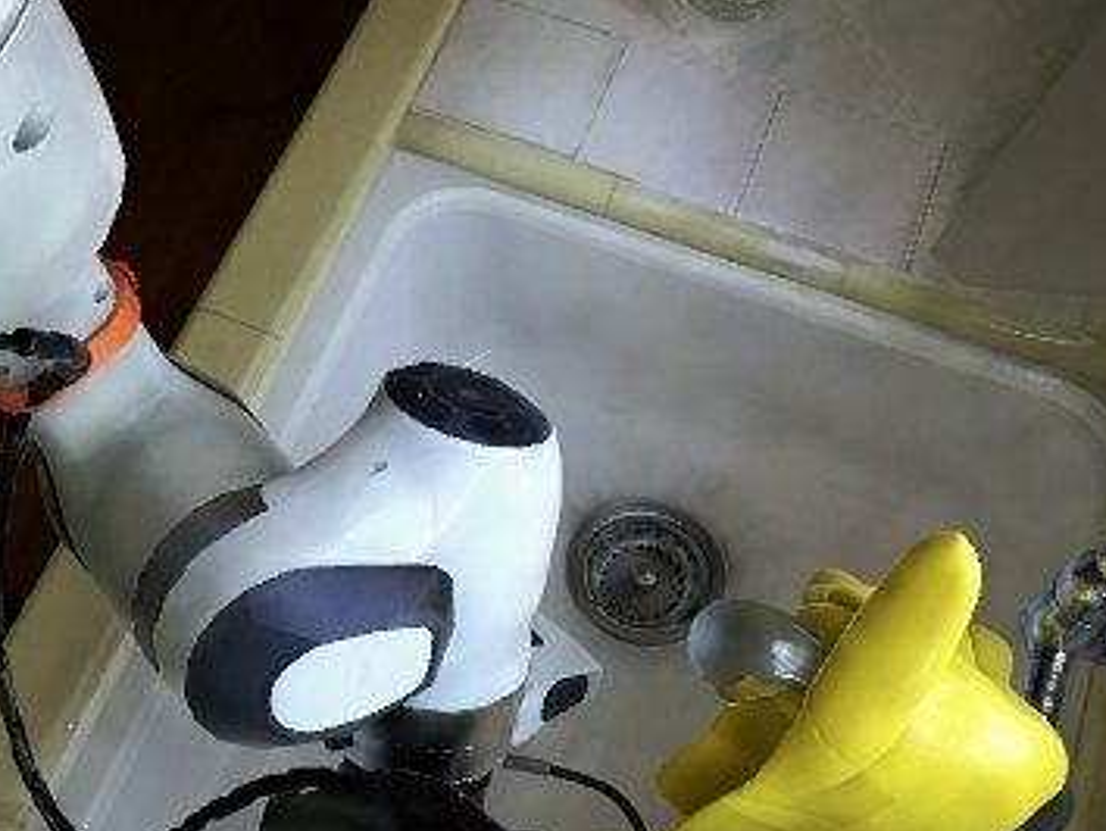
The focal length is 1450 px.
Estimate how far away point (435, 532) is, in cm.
55.0
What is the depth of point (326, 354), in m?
0.864
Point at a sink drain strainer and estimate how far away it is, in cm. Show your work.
Pixel: (638, 585)
Opposite edges: (588, 574), (702, 574)
Apparent size = 702 - 588 = 114 px
Physical size ≈ 7.8 cm
Depth = focal length · physical size / apparent size = 1450 · 7.8 / 114 = 99.2 cm
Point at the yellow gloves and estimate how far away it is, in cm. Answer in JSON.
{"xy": [898, 785], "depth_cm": 55.4}
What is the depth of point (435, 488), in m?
0.542
